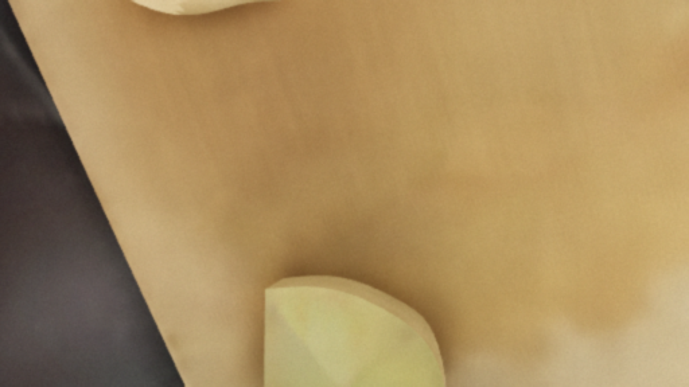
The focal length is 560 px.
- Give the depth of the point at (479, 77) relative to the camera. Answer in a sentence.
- I'd estimate 10.5 centimetres.
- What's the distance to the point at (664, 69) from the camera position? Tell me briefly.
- Depth: 10.6 centimetres.
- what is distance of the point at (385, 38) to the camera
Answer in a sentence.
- It's 10.3 centimetres away.
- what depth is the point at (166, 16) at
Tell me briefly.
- Maybe 10.1 centimetres.
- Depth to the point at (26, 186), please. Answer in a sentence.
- That's 11.8 centimetres.
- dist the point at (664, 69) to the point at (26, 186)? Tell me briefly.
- Close to 12.9 centimetres.
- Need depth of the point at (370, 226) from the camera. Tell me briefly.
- Depth: 11.1 centimetres.
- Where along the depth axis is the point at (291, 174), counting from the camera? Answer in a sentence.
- The camera is 10.9 centimetres from the point at (291, 174).
